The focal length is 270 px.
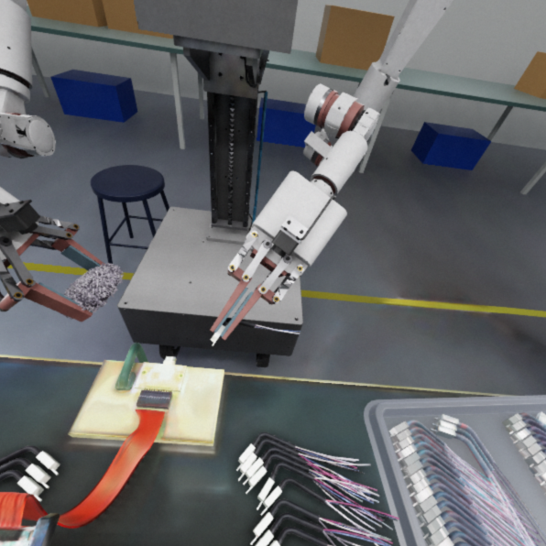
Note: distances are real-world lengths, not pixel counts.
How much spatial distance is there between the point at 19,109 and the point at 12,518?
641 millimetres

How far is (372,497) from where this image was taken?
262 mm

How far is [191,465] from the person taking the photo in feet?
0.856

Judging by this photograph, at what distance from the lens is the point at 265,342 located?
901 mm

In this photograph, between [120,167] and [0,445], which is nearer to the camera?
[0,445]

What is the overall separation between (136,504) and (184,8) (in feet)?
2.244

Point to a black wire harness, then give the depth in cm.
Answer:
(42, 455), 24.2 cm

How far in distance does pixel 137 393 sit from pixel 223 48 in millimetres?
580

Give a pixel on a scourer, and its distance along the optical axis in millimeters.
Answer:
(89, 284), 319 millimeters

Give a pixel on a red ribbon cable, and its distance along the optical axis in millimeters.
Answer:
(150, 431), 257 millimeters

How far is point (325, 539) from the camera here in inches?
9.29

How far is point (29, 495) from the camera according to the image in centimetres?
14.9

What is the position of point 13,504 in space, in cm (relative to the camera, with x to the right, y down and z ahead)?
(-13.8, 12.3, 14.0)

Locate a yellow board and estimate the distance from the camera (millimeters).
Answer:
[180,415], 282 millimeters

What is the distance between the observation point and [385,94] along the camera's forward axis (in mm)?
563

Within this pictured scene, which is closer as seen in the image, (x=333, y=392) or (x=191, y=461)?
(x=191, y=461)

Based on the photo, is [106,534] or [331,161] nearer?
[106,534]

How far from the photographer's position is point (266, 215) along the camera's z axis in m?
0.310

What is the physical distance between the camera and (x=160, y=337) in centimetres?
89.5

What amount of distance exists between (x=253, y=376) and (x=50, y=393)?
22.2cm

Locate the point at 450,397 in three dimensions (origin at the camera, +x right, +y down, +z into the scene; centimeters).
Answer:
(22.8, 16.0, 34.9)
